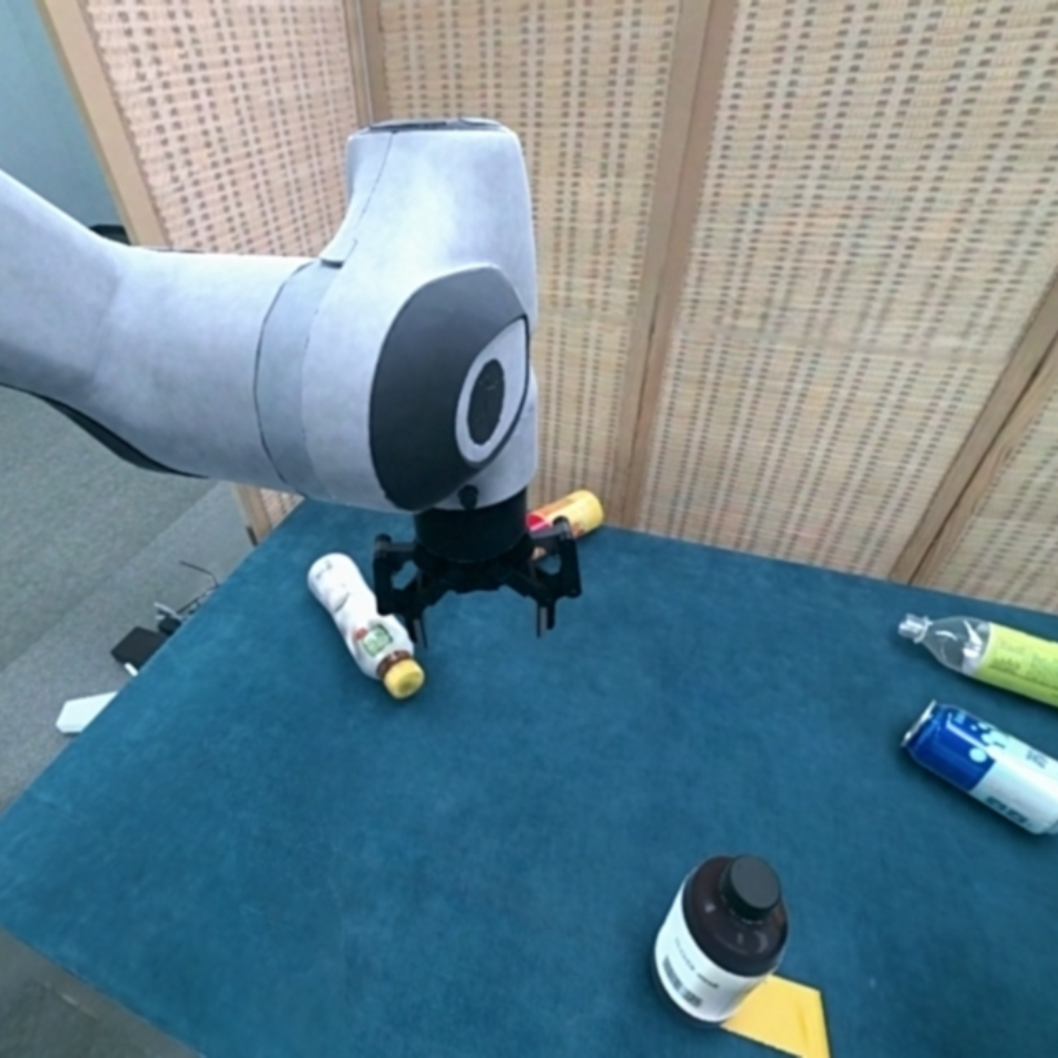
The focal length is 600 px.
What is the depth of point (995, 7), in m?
0.632
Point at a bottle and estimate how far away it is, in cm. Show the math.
Pixel: (1053, 663)
Endpoints: (1024, 694), (1042, 639)
Size in the image = sqrt((1042 - 1024)**2 + (694 - 639)**2) = 58 px
True size ~ 5.9 cm
Distance = focal length * true size / size in the image = 600 * 5.9 / 58 = 61.0 cm
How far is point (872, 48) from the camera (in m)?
0.686
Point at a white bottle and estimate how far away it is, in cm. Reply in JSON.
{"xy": [336, 576], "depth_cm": 75.5}
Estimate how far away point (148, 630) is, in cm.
174.5
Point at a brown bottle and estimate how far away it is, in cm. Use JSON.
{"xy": [728, 949], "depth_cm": 35.4}
